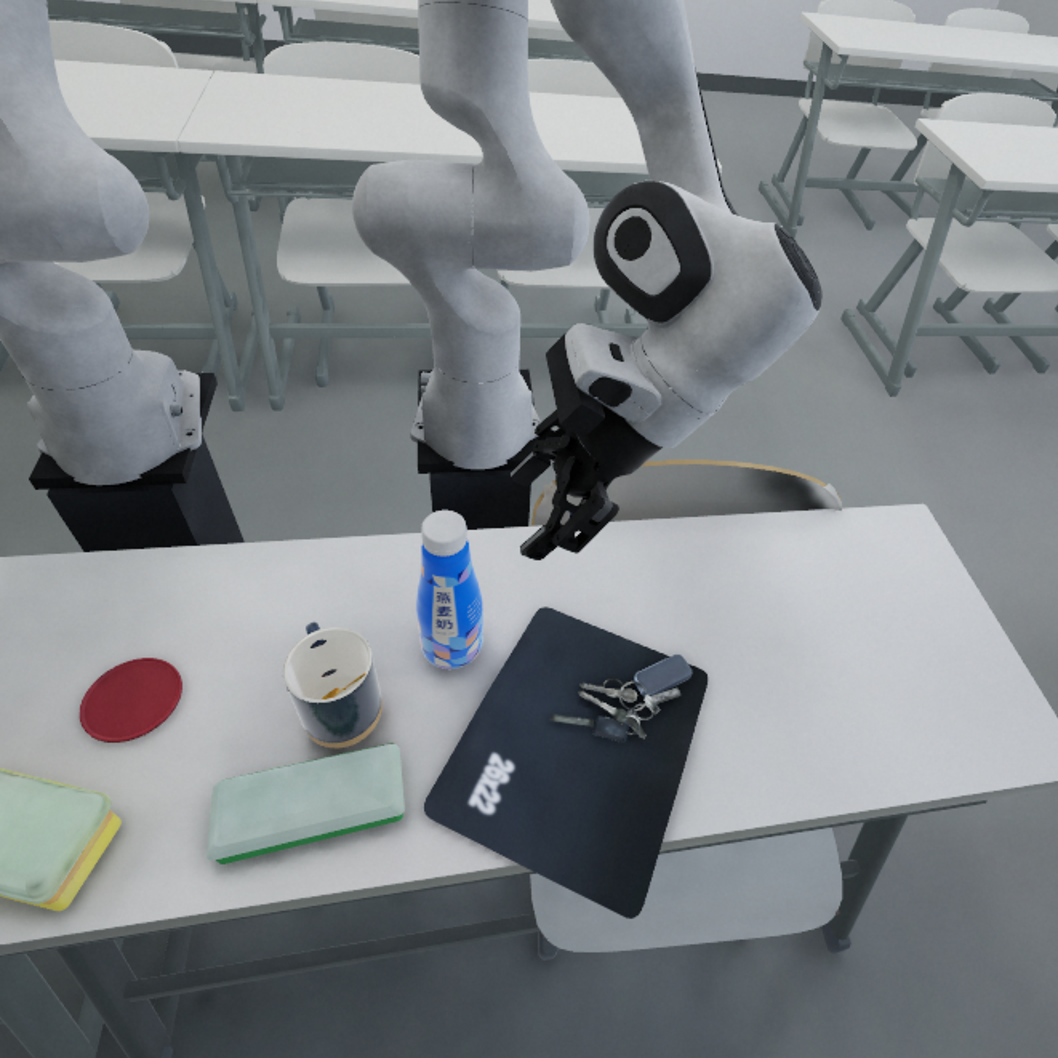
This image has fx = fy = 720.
<question>What is the distance between the camera and the green sponge at (306, 810)?</question>
<answer>Approx. 0.643m.</answer>
<question>What is the distance between the camera and the dark blue mug at (325, 666)?</question>
<answer>Approx. 0.734m.</answer>
<question>What is the distance between the camera and the blue drink bottle at (461, 609)?</question>
<answer>Approx. 0.715m.</answer>
